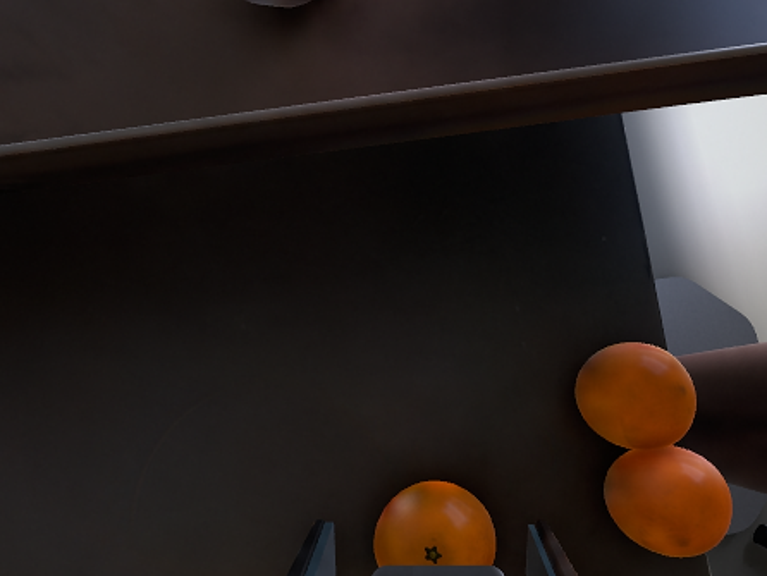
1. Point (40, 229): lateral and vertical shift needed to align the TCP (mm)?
Adjust 185 millimetres left and 118 millimetres up.
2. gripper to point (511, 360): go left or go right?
From what I can see, right.
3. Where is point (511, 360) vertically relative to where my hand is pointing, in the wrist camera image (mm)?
You need 58 millimetres up.
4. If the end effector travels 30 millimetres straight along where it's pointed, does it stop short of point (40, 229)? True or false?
true
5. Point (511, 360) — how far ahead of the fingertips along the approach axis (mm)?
Point (511, 360) is 51 millimetres ahead.
